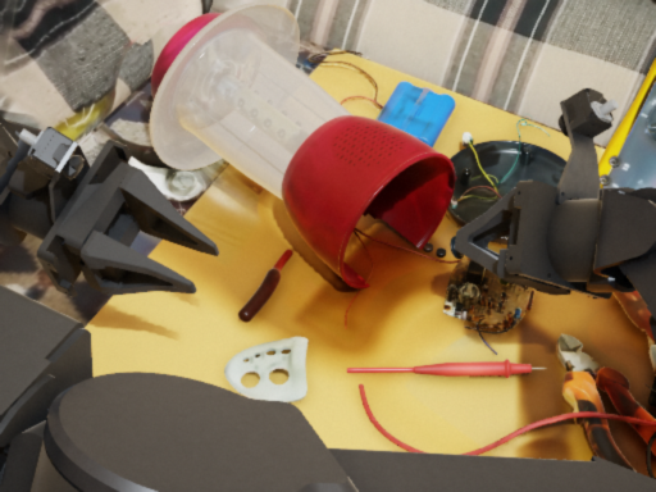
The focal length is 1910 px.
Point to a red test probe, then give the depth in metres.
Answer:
[504, 370], 1.424 metres

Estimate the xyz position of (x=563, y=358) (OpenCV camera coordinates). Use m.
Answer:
(0.177, 0.084, 1.436)

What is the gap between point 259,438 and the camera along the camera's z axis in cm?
83.7

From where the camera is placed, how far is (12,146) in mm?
906

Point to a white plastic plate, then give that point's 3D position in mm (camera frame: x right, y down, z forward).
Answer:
(294,363), at (-25, 87, 1415)

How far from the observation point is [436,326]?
4.814 ft

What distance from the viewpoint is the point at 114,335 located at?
56.83 inches

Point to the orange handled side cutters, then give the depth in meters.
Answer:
(583, 365), 1.429 meters

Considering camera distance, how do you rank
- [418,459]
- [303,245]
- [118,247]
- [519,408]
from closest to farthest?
[418,459]
[118,247]
[519,408]
[303,245]

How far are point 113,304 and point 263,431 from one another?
2.091 ft

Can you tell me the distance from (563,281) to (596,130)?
0.109 meters

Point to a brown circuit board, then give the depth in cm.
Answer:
(504, 305), 148.2 cm

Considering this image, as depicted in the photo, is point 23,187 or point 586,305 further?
point 586,305

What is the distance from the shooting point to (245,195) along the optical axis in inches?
61.49

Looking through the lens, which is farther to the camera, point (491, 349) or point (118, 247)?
point (491, 349)

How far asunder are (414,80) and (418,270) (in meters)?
0.237

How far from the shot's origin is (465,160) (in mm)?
1599

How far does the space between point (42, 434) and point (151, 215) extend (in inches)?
21.84

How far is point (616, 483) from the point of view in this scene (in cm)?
93.1

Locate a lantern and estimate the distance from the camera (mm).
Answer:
(290, 127), 1477 mm

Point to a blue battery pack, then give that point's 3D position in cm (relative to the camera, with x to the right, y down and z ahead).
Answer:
(423, 118), at (8.1, -10.8, 161.4)

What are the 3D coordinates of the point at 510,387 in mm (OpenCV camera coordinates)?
(136, 106, 1426)

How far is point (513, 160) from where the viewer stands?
160.5 cm
